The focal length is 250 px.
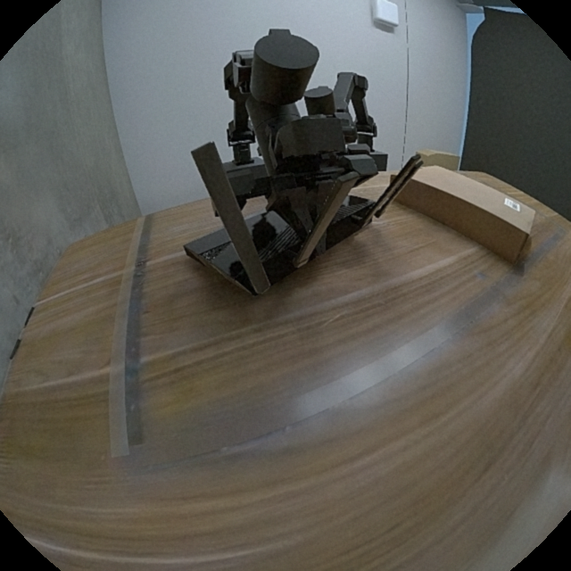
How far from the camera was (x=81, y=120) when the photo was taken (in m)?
0.483

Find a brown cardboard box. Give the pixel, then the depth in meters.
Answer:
[459,201], 0.324 meters

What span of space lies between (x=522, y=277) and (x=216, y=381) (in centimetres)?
42.6

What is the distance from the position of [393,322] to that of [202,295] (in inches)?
7.84

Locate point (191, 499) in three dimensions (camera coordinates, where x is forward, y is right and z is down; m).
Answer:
(0.113, -0.062, 0.140)

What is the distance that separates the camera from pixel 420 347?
0.197m

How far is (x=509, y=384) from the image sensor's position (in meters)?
0.150

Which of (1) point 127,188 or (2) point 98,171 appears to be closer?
(2) point 98,171

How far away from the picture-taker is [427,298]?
0.242 meters

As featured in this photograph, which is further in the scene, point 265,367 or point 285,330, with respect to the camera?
point 285,330

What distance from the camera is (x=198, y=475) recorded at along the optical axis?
127mm

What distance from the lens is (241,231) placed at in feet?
0.606

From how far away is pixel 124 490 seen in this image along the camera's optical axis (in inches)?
4.31

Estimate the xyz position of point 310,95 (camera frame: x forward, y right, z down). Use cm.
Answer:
(36.6, 4.7, -35.1)

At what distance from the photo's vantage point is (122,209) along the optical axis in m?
0.864

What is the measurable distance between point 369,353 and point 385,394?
0.040 meters

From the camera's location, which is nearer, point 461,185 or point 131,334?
point 131,334

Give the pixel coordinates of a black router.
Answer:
(267, 250)

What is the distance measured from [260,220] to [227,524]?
0.316 meters
